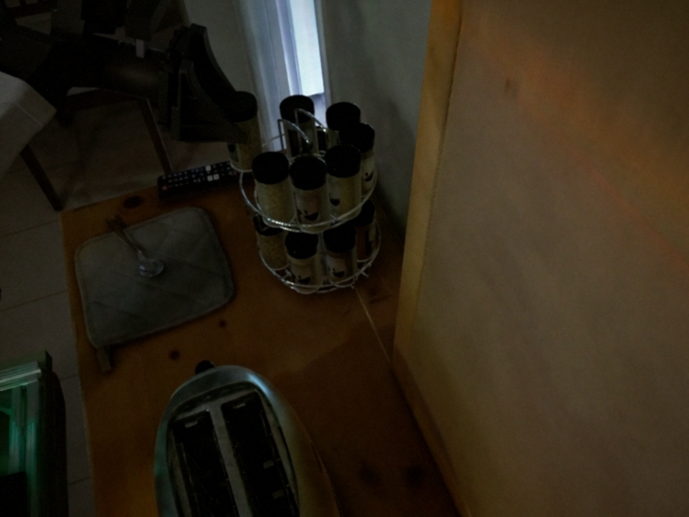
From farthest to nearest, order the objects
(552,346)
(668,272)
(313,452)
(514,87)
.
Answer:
(313,452), (552,346), (514,87), (668,272)

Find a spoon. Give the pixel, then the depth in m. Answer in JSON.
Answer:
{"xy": [158, 270], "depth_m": 0.990}

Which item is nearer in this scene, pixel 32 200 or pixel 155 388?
pixel 155 388

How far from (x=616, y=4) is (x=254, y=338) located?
700mm

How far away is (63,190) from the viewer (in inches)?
94.63

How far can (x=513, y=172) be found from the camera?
0.44 m

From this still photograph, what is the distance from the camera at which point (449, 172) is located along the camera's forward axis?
543 mm

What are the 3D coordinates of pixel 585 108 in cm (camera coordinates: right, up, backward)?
(12.6, 7.9, -35.4)

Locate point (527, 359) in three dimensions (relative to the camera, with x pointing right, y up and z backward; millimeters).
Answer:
(134, -74, -494)

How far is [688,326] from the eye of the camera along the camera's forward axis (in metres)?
0.32

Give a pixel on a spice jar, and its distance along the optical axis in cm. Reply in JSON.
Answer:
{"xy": [236, 152], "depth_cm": 81.5}

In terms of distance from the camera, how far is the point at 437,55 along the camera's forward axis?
1.682 feet

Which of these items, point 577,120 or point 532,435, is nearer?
point 577,120

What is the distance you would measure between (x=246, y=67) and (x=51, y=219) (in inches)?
33.66

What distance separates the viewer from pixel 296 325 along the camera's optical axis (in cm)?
93.5

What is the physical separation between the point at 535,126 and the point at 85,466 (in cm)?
168.5

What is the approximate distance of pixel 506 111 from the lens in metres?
0.43

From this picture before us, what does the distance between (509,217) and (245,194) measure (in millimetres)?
698

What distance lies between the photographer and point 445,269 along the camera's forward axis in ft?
1.99

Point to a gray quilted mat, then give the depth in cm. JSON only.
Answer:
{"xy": [150, 308], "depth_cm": 95.4}
